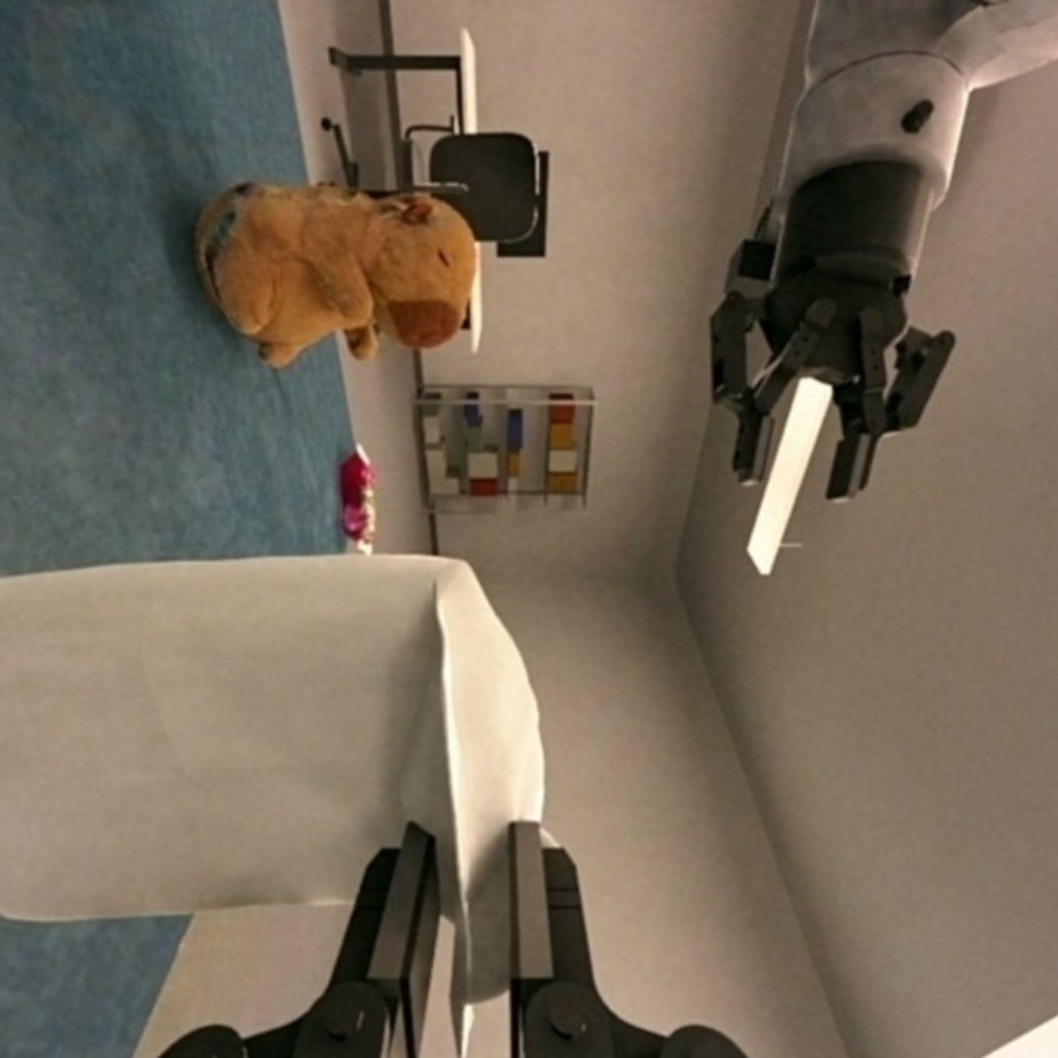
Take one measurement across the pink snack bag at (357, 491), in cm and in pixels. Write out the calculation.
True span ≈ 14.7 cm
Opposite edges: (356, 451), (359, 547)
Span in pixels = √((359 - 356)² + (547 - 451)²) = 96 px
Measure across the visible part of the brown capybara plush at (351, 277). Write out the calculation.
True span ≈ 21.5 cm
Opposite edges: (199, 271), (473, 282)
Span in pixels = √((473 - 199)² + (282 - 271)²) = 274 px
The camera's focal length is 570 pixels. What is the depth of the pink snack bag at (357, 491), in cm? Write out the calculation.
Depth = focal length · true span / span in pixels = 570 · 14.7 / 96 = 87.3 cm
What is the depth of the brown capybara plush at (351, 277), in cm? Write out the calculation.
Depth = focal length · true span / span in pixels = 570 · 21.5 / 274 = 44.7 cm
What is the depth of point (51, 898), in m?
0.142
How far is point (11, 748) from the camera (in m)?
0.118
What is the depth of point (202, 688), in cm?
11.1
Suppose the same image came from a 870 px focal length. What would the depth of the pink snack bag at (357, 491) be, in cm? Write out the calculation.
Depth = focal length · true span / span in pixels = 870 · 14.7 / 96 = 133.2 cm
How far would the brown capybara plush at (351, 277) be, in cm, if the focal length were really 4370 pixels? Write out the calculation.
Depth = focal length · true span / span in pixels = 4370 · 21.5 / 274 = 342.9 cm
